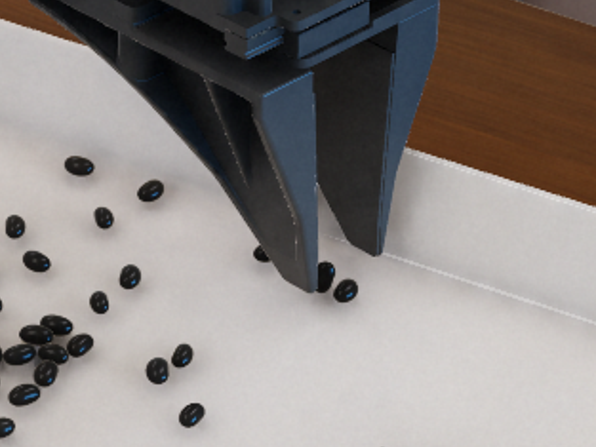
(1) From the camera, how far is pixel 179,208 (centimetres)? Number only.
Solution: 109
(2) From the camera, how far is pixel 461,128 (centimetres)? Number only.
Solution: 114
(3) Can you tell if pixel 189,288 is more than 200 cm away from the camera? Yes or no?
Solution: no
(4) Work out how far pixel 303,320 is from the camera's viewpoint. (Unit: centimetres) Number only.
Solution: 104
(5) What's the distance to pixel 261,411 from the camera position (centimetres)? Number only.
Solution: 100
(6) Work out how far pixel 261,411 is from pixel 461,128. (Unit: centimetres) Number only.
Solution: 17
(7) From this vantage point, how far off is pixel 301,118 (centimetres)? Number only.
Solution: 99
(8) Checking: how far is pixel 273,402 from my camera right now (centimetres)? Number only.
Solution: 100
